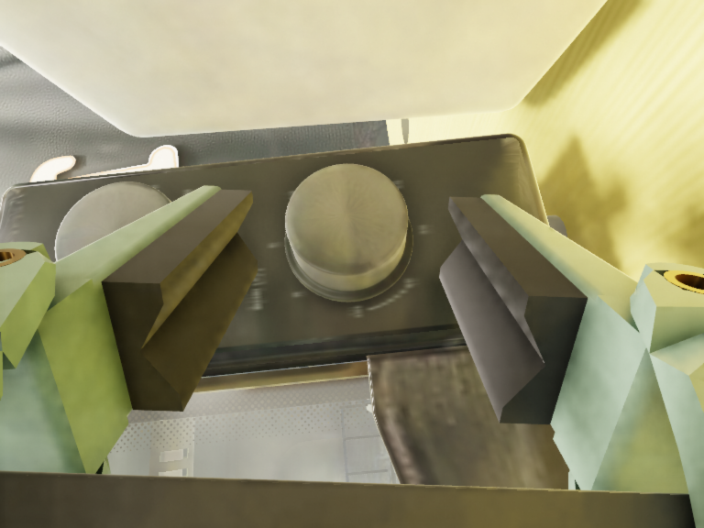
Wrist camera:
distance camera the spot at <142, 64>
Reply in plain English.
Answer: The spot at <142, 64> sits 11.0 cm from the camera.
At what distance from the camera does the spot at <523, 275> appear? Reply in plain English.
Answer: From the lens, the spot at <523, 275> is about 5.7 cm away.
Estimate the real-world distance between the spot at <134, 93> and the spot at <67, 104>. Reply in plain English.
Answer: The distance of the spot at <134, 93> from the spot at <67, 104> is about 95.7 cm.
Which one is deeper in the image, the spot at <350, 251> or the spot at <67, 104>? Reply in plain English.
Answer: When the spot at <67, 104> and the spot at <350, 251> are compared by camera distance, the farther is the spot at <67, 104>.
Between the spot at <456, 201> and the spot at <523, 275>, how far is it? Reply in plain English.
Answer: The distance from the spot at <523, 275> to the spot at <456, 201> is 3.9 cm.
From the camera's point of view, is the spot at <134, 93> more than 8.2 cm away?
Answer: yep
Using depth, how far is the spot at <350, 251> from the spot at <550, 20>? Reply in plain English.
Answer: The Euclidean distance from the spot at <350, 251> to the spot at <550, 20> measures 7.7 cm.
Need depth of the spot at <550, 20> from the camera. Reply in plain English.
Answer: The spot at <550, 20> sits 10.3 cm from the camera.
